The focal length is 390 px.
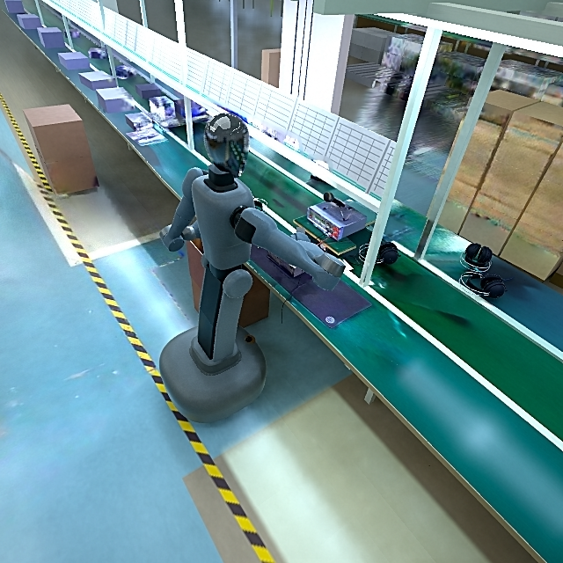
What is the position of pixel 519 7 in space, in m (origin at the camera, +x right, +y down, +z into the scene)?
(0.887, -1.021, 1.441)

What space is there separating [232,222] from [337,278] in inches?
18.14

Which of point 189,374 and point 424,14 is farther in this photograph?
point 189,374

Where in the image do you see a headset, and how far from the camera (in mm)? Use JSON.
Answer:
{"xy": [496, 288], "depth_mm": 1963}

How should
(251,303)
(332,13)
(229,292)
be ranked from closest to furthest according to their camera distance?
(332,13)
(229,292)
(251,303)

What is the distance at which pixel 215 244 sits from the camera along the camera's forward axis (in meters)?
1.603

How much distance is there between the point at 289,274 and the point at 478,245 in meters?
1.102

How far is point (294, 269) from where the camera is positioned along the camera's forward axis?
200.5cm

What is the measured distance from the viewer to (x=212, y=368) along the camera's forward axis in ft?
6.746

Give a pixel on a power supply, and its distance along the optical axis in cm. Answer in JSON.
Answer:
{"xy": [337, 229], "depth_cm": 218.1}

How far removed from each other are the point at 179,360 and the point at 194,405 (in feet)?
0.922

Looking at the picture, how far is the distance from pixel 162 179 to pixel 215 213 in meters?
1.503

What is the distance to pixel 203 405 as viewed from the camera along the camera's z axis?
1.986 meters

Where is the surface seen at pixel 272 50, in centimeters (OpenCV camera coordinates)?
(-8.0, -199.2, 333.7)

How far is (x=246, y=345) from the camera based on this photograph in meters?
2.253

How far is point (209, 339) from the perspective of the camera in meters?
1.993

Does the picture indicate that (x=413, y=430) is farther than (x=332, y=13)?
Yes

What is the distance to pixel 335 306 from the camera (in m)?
1.909

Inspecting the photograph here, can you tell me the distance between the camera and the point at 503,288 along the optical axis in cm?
196.7
